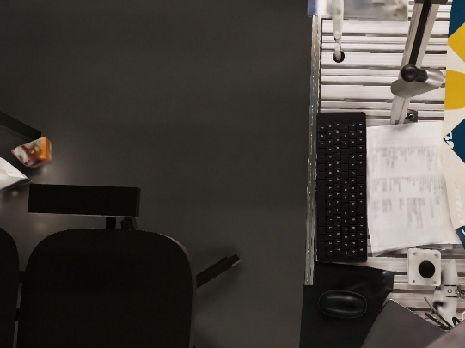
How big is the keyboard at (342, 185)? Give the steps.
True size ≈ 34.6 cm
Endpoints: (342, 111), (342, 262)
Size in the image = 262 - 111 = 151 px
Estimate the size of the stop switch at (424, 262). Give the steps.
True size ≈ 8.5 cm
Endpoints: (423, 285), (426, 246)
Size in the image = sqrt((426 - 423)^2 + (285 - 246)^2) = 39 px
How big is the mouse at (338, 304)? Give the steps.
True size ≈ 10.8 cm
Endpoints: (318, 304), (367, 304)
Size in the image = 367 - 318 = 49 px
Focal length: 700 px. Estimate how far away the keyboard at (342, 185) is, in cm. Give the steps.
Depth = focal length * true size / size in the image = 700 * 34.6 / 151 = 160.4 cm
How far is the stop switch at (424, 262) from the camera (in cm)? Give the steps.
Depth = focal length * true size / size in the image = 700 * 8.5 / 39 = 152.6 cm
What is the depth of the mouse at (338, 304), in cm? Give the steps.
Depth = focal length * true size / size in the image = 700 * 10.8 / 49 = 154.3 cm
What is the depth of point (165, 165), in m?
2.370
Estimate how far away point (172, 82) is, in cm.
240.4
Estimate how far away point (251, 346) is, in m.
2.292
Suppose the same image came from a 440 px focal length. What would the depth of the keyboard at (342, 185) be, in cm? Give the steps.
Depth = focal length * true size / size in the image = 440 * 34.6 / 151 = 100.8 cm
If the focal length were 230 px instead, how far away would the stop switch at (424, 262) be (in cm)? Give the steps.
Depth = focal length * true size / size in the image = 230 * 8.5 / 39 = 50.1 cm
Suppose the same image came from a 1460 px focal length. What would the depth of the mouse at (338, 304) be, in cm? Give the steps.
Depth = focal length * true size / size in the image = 1460 * 10.8 / 49 = 321.8 cm
